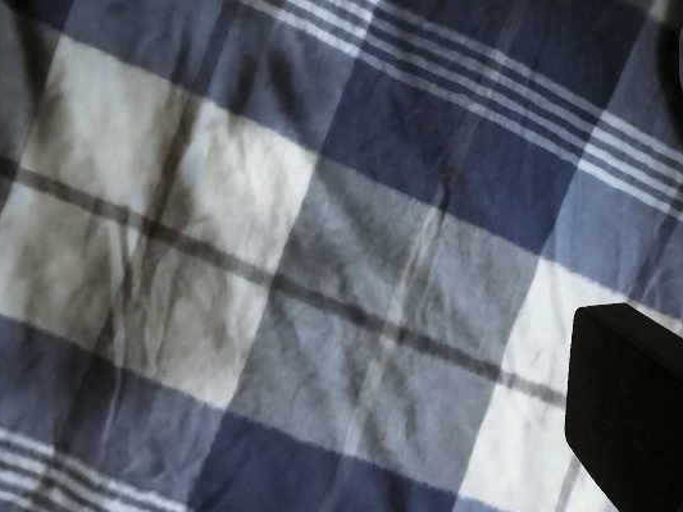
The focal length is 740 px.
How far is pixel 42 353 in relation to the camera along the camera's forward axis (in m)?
0.41

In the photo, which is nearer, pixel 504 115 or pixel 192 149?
pixel 192 149

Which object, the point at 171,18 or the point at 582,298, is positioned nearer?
the point at 171,18

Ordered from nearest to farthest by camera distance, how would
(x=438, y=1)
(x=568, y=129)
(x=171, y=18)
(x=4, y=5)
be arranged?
(x=4, y=5)
(x=171, y=18)
(x=438, y=1)
(x=568, y=129)

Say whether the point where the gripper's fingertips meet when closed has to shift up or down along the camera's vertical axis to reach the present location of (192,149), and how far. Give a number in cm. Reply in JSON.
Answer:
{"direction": "up", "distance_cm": 7.4}

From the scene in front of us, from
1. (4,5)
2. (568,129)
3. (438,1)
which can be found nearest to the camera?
(4,5)

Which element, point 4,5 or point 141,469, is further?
point 141,469

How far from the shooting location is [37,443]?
1.358 ft

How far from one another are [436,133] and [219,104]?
127 millimetres

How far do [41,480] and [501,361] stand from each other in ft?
0.93

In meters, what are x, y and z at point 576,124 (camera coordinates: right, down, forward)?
(0.143, -0.080, 0.456)

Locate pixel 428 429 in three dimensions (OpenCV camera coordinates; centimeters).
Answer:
(5.3, 10.6, 45.2)

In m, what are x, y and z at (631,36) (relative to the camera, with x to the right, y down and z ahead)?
(0.175, -0.133, 0.451)

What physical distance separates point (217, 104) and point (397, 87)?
106 mm

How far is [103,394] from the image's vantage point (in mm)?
412

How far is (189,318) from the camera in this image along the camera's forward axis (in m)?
0.41

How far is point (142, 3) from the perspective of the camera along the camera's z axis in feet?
1.29

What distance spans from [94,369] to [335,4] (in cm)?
24.8

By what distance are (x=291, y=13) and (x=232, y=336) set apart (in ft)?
0.61

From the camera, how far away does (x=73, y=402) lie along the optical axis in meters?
0.41

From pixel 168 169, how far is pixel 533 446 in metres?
0.29

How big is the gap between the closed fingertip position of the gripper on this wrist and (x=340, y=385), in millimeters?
322

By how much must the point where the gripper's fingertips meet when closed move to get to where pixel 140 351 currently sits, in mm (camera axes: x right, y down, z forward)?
(-103, 40, 290)

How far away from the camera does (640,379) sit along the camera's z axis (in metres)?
0.09

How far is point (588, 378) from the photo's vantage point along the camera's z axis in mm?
100

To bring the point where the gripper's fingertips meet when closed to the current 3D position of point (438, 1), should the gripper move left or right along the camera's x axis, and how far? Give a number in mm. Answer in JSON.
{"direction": "right", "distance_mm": 65}

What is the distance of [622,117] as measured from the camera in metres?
0.46
